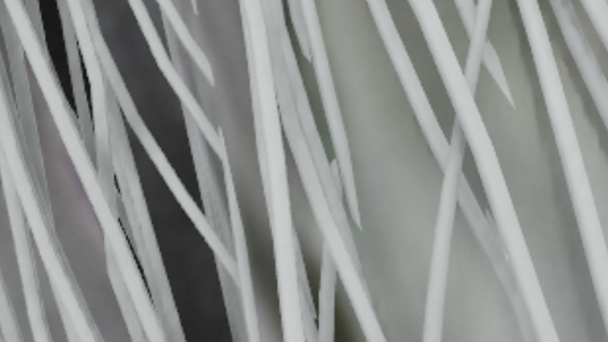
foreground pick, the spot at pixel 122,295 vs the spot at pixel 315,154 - the spot at pixel 315,154
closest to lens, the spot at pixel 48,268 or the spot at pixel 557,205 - the spot at pixel 557,205
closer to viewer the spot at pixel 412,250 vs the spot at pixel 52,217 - the spot at pixel 412,250
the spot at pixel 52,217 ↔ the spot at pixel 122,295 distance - 2.5 centimetres
